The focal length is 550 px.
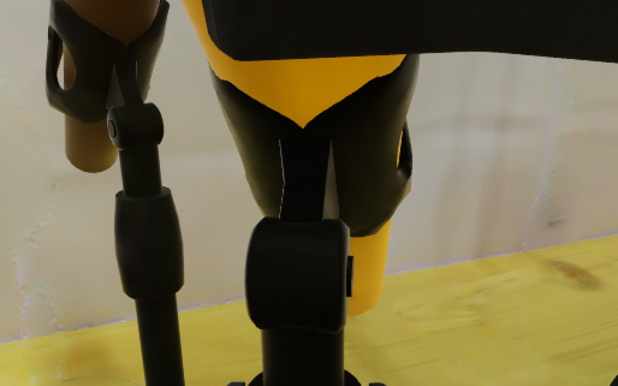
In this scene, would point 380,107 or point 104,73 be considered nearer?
point 380,107

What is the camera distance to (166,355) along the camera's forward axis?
211mm

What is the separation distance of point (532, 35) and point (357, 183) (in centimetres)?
3.8

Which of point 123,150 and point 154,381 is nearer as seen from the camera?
point 123,150

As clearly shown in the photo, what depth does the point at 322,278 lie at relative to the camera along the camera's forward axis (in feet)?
0.236

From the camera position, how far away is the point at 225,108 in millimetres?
85

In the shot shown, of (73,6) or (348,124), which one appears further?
(73,6)

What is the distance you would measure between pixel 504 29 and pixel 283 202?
0.037 metres

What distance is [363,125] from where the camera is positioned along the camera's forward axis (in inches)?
3.16

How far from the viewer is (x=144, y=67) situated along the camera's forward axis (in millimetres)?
196

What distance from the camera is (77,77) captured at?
190mm

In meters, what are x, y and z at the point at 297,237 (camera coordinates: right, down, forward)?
(-0.002, 0.006, 0.075)

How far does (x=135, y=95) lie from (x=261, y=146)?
11.7 cm

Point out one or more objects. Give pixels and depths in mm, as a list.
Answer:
- black microphone stand [361, 174]: 91 mm

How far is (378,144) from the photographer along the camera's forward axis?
0.086m

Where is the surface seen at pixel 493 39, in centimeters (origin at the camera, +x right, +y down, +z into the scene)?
(2.1, -1.7, 6.3)

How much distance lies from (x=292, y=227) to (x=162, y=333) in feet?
0.493

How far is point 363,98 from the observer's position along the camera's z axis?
7.5 centimetres
